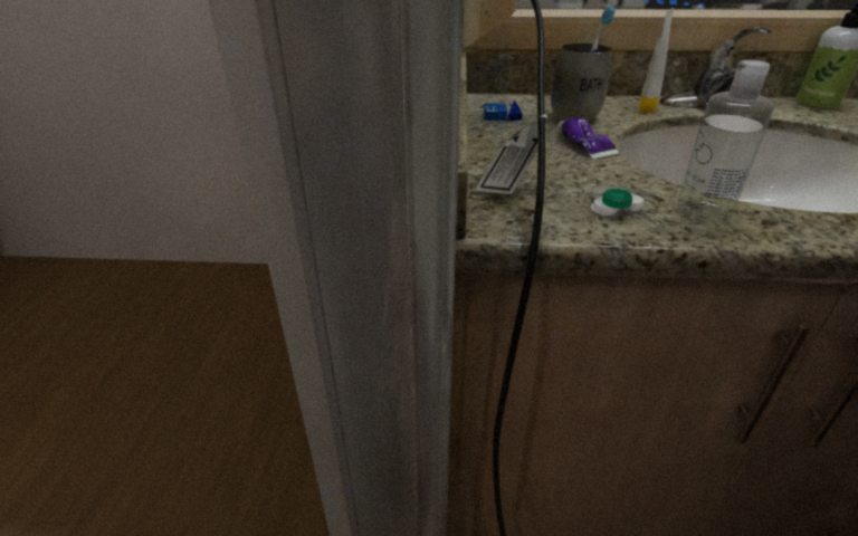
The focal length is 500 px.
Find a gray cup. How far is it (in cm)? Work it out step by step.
Pixel: (584, 98)
Edges: (554, 78), (607, 86)
Apparent span = sqrt((607 - 554)^2 + (86 - 78)^2) = 54 px
Physical span: about 8.3 cm
Depth = focal length * physical span / apparent span = 500 * 8.3 / 54 = 76.9 cm
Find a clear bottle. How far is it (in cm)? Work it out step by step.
Pixel: (730, 164)
Edges: (702, 221), (742, 99)
Apparent span = sqrt((742 - 702)^2 + (221 - 99)^2) = 128 px
Physical span: about 12.7 cm
Depth = focal length * physical span / apparent span = 500 * 12.7 / 128 = 49.6 cm
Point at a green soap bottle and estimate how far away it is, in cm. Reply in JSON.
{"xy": [835, 82], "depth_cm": 84.1}
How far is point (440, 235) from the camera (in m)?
0.453
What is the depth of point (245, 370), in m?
1.495
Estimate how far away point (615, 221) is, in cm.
55.0
